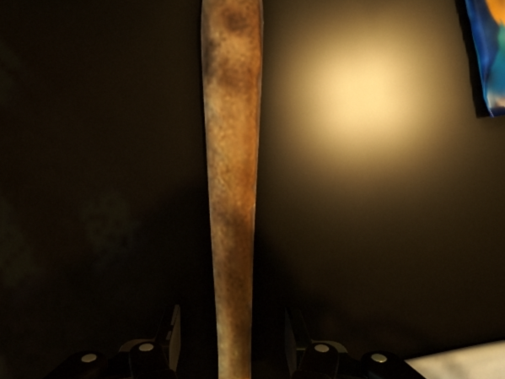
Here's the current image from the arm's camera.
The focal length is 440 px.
Straight-line distance, gripper fingertips to the spot at pixel (x=496, y=174)?
a: 83mm
b: 139mm
Answer:
b
Relative move from jaws to the spot at pixel (x=281, y=135)?
a: 22mm to the left, 87mm down, 7mm forward
b: 22mm to the right, 87mm up, 7mm forward
c: 22mm to the right, 87mm down, 7mm forward
d: 22mm to the left, 87mm up, 7mm forward
Answer:
b
For the fingers to point straight at the spot at pixel (x=343, y=326), how much horizontal and vertical travel is needed?
a: 53mm to the right, 4mm down
b: 53mm to the left, 4mm down
Answer:
a
From the tips of the fingers, how far forward along the approach axis is the spot at pixel (x=343, y=326)?
Answer:
7mm.
